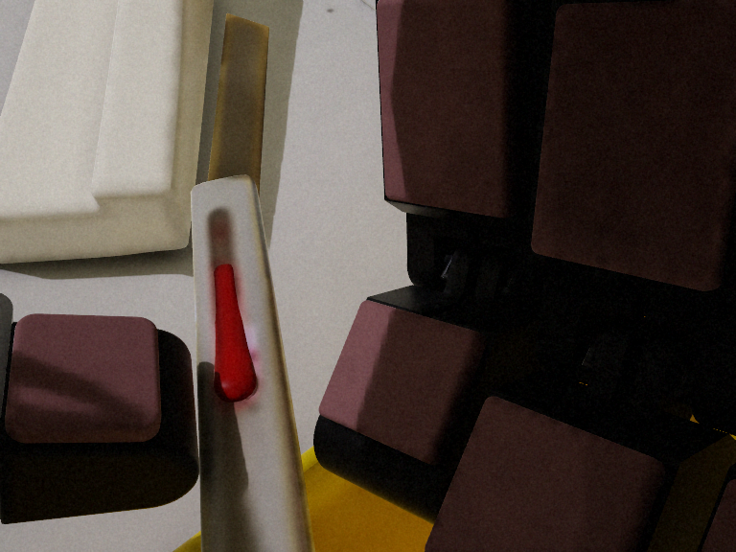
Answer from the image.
The surface at (167, 130) and the surface at (482, 16) differ in depth, and the closer of them is the surface at (482, 16).
From the viewpoint of this photo, the surface at (400, 58) is 0.125m away.
The camera's distance to the surface at (59, 72) comes out to 0.287m.
